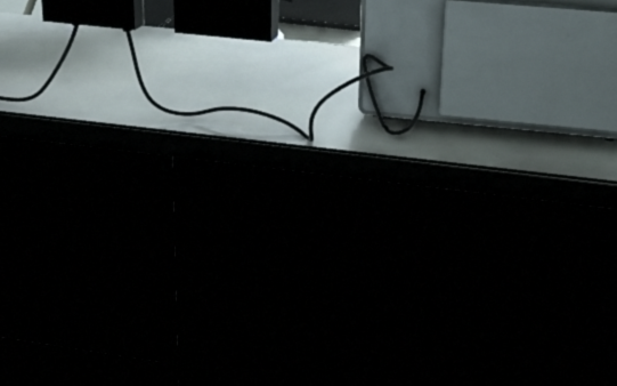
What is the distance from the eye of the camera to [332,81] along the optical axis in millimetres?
2009

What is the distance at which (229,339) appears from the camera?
73.19 inches

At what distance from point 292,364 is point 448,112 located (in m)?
0.473

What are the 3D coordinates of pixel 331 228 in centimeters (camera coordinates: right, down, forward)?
(3.5, 5.4, 173.7)

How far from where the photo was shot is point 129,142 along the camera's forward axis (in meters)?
1.770

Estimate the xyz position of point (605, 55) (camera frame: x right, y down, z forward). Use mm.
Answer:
(430, -199, 1654)

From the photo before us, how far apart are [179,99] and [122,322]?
37.5 cm

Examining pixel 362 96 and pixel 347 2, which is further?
pixel 347 2

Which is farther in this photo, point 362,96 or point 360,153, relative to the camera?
point 362,96

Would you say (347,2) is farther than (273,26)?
Yes

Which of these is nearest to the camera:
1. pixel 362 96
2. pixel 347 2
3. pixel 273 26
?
pixel 273 26

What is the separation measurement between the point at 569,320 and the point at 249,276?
495 mm

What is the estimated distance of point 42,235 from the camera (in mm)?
1879

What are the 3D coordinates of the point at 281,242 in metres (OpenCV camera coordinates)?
(-0.042, 0.076, 1.769)

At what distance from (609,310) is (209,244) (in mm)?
615

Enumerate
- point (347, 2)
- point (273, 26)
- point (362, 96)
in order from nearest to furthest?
point (273, 26)
point (362, 96)
point (347, 2)

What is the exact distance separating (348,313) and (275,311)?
0.118 meters

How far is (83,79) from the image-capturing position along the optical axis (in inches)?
78.29

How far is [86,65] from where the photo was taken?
81.26 inches

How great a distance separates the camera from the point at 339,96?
1932mm

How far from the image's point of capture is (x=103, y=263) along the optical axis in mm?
1868

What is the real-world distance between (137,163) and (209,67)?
1.136 feet

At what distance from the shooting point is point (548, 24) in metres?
1.657
